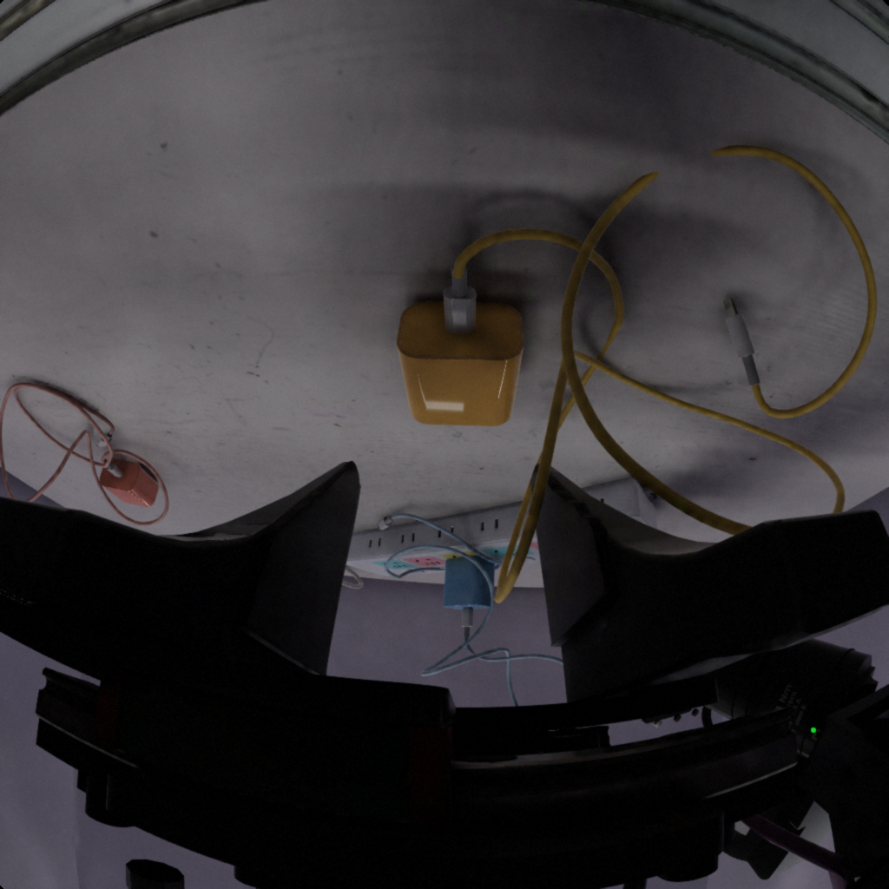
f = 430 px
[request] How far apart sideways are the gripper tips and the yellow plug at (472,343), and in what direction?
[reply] Right 0.9 cm
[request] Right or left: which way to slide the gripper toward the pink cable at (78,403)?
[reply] Left
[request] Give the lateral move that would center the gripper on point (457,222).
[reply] Right 0.3 cm
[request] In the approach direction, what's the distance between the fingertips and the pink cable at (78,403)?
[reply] 6.7 cm
